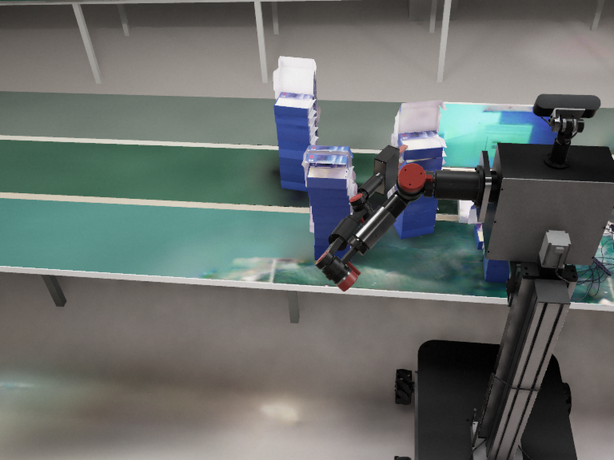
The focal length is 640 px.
Prompt: I want to know how far the open blue box at (x=416, y=120) is from the camera. In m, please. Answer in a sentence.
Response: Along the camera's viewing axis, the open blue box at (x=416, y=120) is 2.18 meters out.

Prompt: I want to know how far the spot at (x=577, y=224) is from the camera. In m, please. Answer in a sentence.
Response: Along the camera's viewing axis, the spot at (x=577, y=224) is 1.70 meters out.

Prompt: I want to know how far the spot at (x=235, y=353) is from the camera. In m, please. Answer in a sentence.
Response: Along the camera's viewing axis, the spot at (x=235, y=353) is 2.99 meters out.

Prompt: I want to know how far the spot at (x=323, y=425) is from the camera. In m, please. Answer in a sentence.
Response: Along the camera's viewing axis, the spot at (x=323, y=425) is 2.70 meters out.

Prompt: I want to know how far the spot at (x=82, y=208) is from the camera. In m, please. Answer in a sentence.
Response: Along the camera's viewing axis, the spot at (x=82, y=208) is 2.69 meters out.

Prompt: I want to know how far the spot at (x=240, y=156) is from the camera. In m, please. Answer in a sentence.
Response: Along the camera's viewing axis, the spot at (x=240, y=156) is 2.92 meters out.

Prompt: Find the depth of the spot at (x=177, y=235). In m, please. Answer in a sentence.
Response: From the viewpoint of this photo, the spot at (x=177, y=235) is 2.54 meters away.

